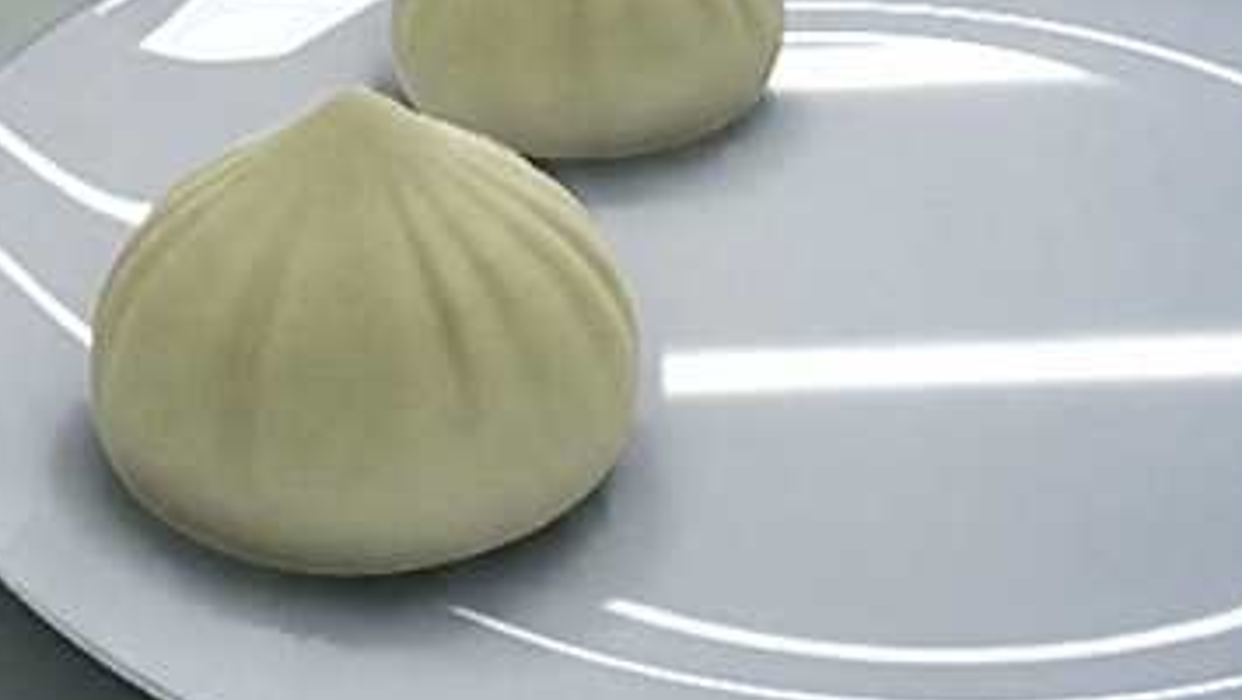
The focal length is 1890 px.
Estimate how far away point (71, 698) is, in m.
0.244
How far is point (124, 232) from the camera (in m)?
0.329
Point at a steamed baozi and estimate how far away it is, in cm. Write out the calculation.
Location: (372, 267)
Endpoints: (116, 470), (597, 229)
Size in pixels = sqrt((597 - 116)^2 + (470 - 229)^2) = 538 px
Physical size: about 7.2 cm
Distance from the camera = focal length * physical size / size in pixels = 1890 * 7.2 / 538 = 25.3 cm
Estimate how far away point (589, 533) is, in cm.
25.4
